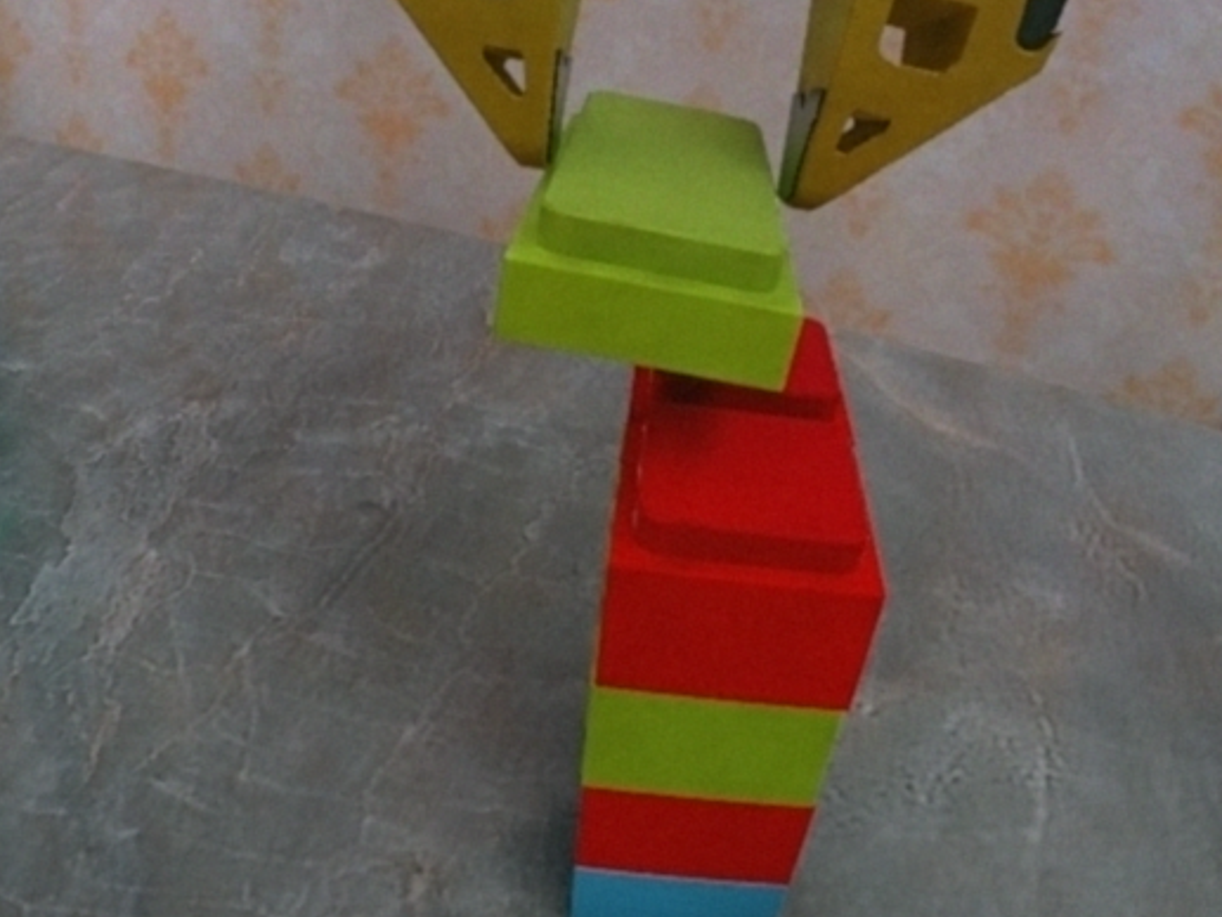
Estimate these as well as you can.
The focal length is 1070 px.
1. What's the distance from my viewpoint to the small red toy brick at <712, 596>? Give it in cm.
about 11.7 cm
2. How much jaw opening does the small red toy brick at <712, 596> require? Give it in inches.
about 1.2 in
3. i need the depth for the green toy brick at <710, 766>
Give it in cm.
about 13.1 cm
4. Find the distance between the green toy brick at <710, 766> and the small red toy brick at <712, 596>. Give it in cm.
about 2.9 cm
